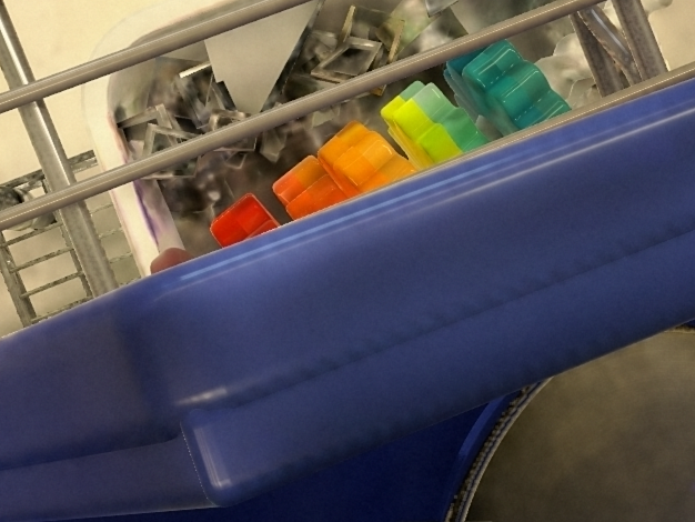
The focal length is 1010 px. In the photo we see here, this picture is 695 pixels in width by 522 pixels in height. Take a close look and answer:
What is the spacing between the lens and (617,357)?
0.178 m

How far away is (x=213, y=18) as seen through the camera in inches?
7.35

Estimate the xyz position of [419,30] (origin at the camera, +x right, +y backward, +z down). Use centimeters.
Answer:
(4.5, -62.9, -14.5)

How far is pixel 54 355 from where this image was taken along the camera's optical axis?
6.1 centimetres

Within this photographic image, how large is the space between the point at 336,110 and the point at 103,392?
626mm

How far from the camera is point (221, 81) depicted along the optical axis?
0.653 m

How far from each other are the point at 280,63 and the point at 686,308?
0.584 meters

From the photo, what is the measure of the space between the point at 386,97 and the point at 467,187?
639mm

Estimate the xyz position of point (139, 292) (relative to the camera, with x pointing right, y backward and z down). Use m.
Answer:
(-0.011, -0.054, 0.002)

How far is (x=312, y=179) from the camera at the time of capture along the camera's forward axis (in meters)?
0.569

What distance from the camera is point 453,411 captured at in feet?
0.177

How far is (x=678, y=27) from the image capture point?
3.045 feet

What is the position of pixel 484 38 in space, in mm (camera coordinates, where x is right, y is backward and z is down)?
(26, -190, -43)

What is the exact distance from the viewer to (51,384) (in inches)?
2.44

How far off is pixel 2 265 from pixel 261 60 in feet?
0.889

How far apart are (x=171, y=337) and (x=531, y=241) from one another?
0.064 ft

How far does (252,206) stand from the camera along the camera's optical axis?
559 millimetres

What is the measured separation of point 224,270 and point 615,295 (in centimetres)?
2.1
